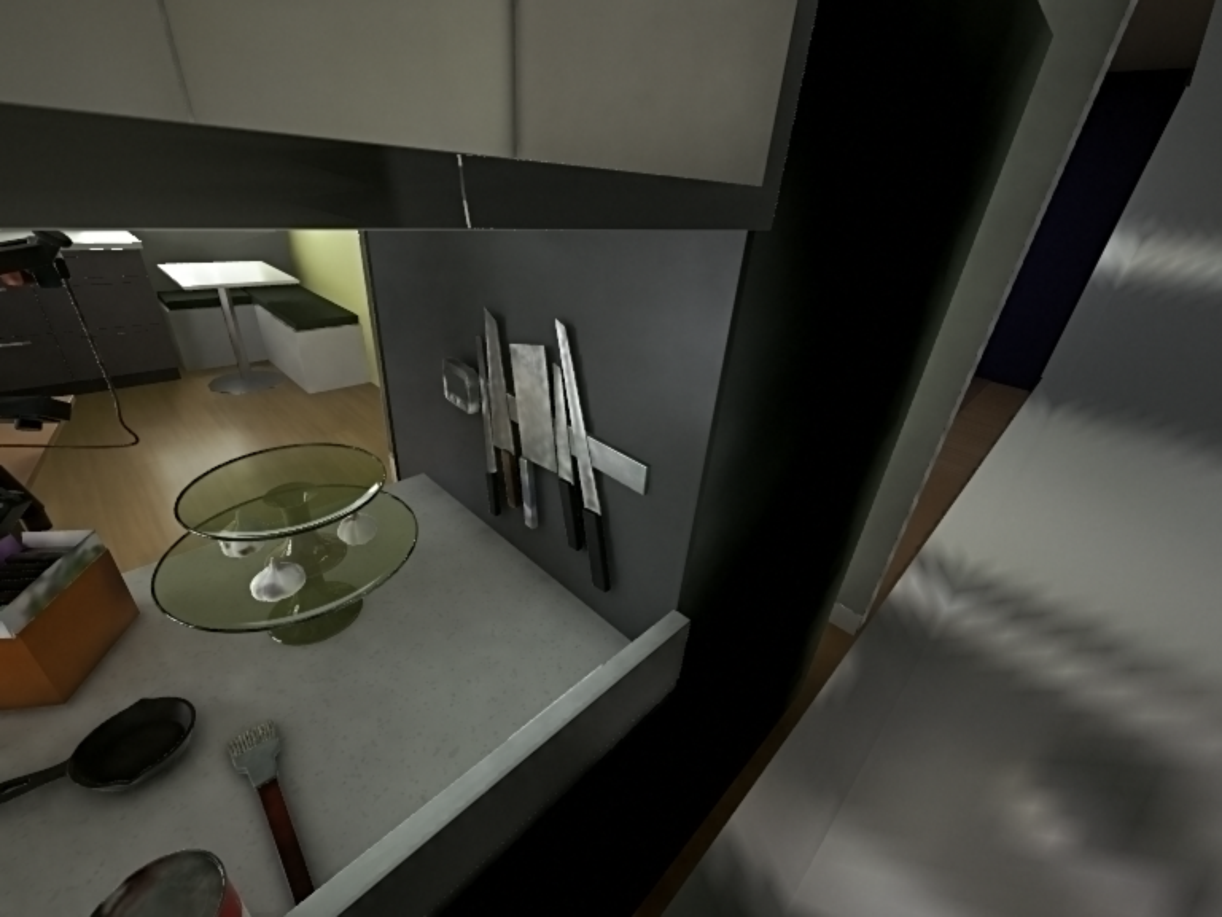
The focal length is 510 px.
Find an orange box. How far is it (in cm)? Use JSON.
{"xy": [86, 613], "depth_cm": 58.3}
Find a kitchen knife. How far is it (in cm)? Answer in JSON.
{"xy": [586, 479], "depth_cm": 63.8}
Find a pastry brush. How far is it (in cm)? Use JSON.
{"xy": [298, 876], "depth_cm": 43.0}
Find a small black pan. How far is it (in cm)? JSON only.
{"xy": [94, 761], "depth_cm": 49.7}
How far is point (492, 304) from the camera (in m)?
0.689
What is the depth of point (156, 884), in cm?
33.9
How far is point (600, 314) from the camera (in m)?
0.552
